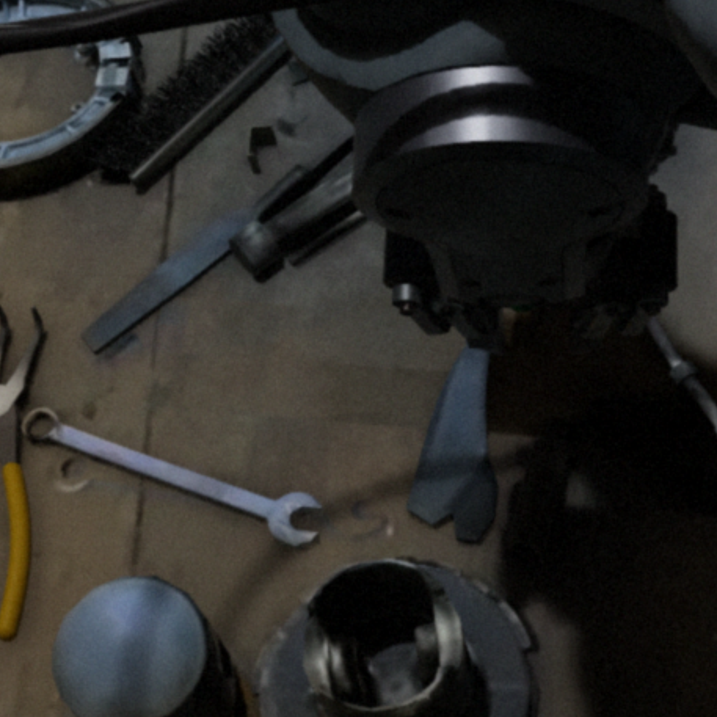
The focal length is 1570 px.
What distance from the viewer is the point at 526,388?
2.201 feet

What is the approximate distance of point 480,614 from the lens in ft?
2.01

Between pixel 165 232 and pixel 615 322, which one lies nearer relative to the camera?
pixel 615 322

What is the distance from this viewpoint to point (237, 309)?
0.71m

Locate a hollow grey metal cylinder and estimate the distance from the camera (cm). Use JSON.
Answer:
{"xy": [416, 675], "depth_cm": 60.2}

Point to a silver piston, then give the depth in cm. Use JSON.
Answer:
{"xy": [123, 661], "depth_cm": 57.0}

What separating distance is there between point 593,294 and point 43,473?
291mm

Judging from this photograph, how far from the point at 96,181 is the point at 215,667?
28.4cm

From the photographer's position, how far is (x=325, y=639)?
22.47 inches

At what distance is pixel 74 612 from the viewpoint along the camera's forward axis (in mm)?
586

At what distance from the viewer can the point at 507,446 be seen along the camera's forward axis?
65.8 cm

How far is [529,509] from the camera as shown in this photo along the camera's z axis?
625mm

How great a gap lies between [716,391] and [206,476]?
0.22m

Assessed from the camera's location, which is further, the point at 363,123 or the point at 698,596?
the point at 698,596

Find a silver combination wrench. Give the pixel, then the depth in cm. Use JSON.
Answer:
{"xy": [283, 520], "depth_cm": 65.1}

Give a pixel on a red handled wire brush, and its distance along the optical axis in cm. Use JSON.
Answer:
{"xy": [132, 160], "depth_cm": 75.5}

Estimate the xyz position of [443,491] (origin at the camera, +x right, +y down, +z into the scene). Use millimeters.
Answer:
(35, 55, 647)

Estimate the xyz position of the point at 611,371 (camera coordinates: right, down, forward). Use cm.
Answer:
(10.8, 0.5, 66.9)

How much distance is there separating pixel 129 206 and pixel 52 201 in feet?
0.13

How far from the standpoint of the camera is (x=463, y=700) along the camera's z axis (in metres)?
0.58

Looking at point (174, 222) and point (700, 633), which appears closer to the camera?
point (700, 633)
